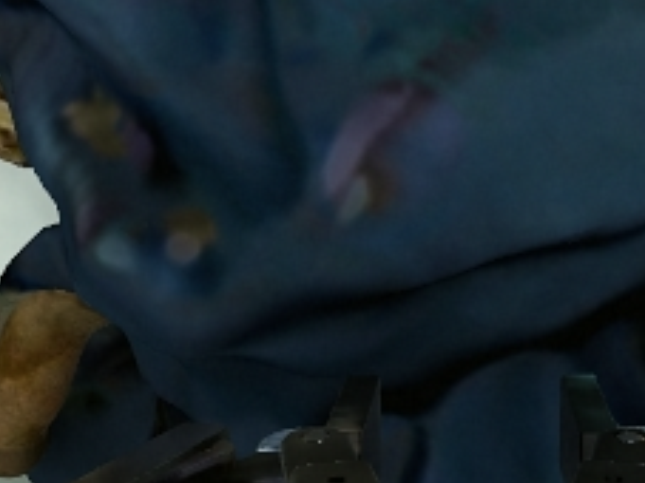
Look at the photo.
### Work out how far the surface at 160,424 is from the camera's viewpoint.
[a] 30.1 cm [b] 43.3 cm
a

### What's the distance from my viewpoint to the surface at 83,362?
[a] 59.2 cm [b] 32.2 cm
b

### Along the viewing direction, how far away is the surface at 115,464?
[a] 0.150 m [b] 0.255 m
a

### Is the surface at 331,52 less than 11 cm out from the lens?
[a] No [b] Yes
a

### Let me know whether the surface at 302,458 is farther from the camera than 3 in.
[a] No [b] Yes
b

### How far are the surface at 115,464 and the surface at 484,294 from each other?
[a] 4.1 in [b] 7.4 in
a

